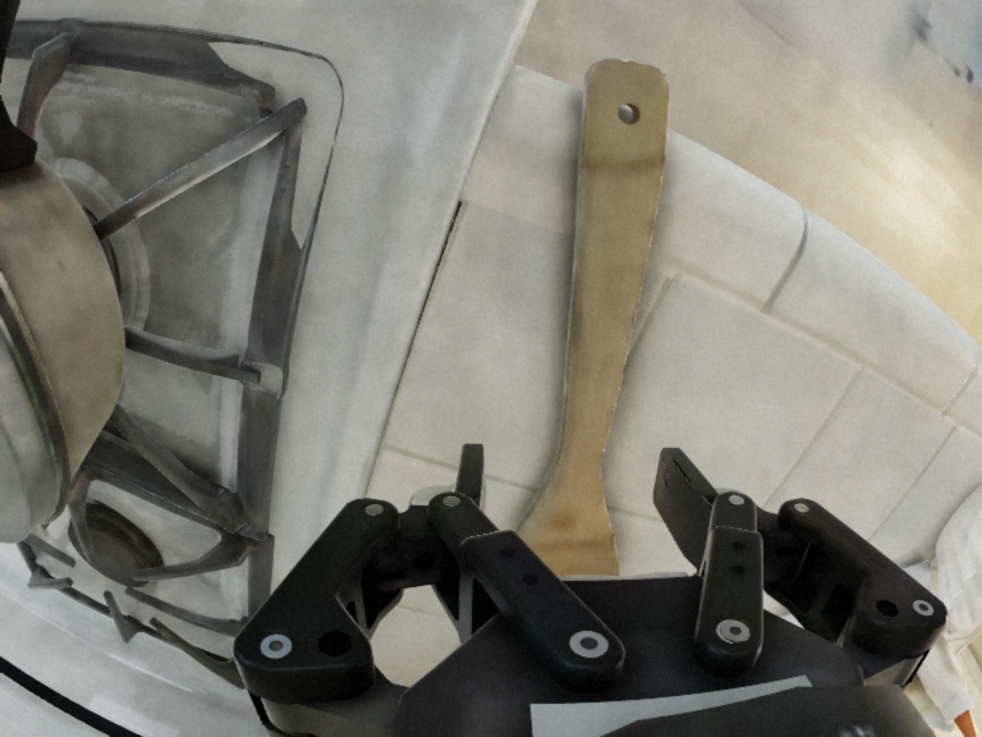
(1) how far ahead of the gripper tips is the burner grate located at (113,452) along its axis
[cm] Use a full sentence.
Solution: Moving straight along its axis, the tool tip reaches the level of the burner grate located at (113,452) after 4.7 cm.
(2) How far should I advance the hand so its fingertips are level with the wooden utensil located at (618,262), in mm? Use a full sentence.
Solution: The forward offset of the wooden utensil located at (618,262) from the gripper's fingertips along the tool axis is 8 mm.
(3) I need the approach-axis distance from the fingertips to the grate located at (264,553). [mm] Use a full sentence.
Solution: The gripper's remaining advance to be level with the grate located at (264,553) is 64 mm.
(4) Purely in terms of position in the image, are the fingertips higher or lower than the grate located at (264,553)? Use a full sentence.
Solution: The fingertips are higher in the image.
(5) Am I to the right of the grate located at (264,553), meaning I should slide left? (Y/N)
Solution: Y
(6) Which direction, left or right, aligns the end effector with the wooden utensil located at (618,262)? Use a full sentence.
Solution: Relative to my fingers, the wooden utensil located at (618,262) is on my right.
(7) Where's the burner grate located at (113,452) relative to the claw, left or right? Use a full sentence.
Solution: Relative to the end effector, the burner grate located at (113,452) falls on the left.
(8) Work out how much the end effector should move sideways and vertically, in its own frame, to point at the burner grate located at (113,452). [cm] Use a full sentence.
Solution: To line the gripper up with the burner grate located at (113,452) in its own frame, it should move 23.9 cm left and 2.6 cm down.
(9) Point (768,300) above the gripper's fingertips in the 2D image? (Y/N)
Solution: Y.
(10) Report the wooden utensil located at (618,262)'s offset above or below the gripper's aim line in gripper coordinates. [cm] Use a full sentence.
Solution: The TCP, moving up or down in the end effector's frame to center on the wooden utensil located at (618,262), needs to go 6.9 cm up.
